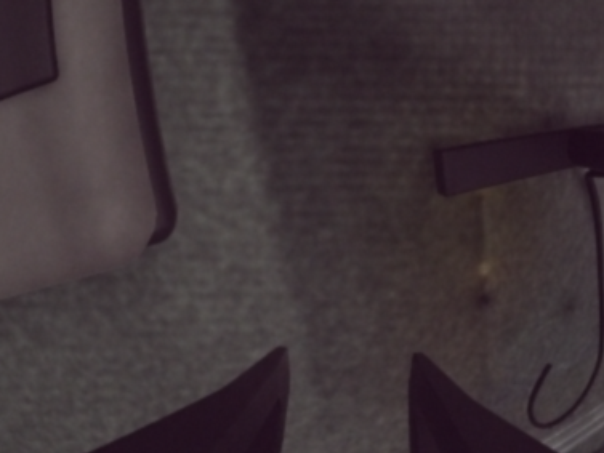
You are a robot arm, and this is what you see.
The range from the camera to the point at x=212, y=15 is 16.3 inches.
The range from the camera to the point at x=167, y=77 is 16.5 inches.
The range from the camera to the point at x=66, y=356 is 18.2 inches.
